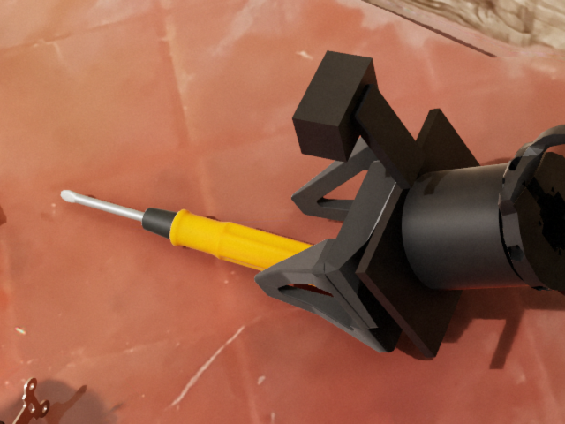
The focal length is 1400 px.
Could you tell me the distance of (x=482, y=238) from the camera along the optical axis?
624mm

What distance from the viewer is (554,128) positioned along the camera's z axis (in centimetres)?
60.5

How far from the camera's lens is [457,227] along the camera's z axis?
632 millimetres

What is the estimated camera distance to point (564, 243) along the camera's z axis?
636mm

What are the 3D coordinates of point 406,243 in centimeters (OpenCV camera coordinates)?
(5.8, 1.5, 65.1)

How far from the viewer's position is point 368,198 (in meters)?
0.67

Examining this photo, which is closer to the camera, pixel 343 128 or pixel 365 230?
pixel 343 128

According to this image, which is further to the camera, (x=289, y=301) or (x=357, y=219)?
(x=289, y=301)

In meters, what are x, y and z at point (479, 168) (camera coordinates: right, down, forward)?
(0.091, -0.020, 0.646)

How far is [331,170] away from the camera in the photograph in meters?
0.72

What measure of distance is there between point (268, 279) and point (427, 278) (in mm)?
93

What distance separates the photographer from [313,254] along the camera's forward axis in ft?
2.18

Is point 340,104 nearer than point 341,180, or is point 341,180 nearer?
point 340,104

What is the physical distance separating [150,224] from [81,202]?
0.149ft

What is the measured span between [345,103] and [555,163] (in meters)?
0.10

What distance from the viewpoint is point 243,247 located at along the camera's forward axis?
743mm

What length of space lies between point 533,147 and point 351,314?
0.406 ft
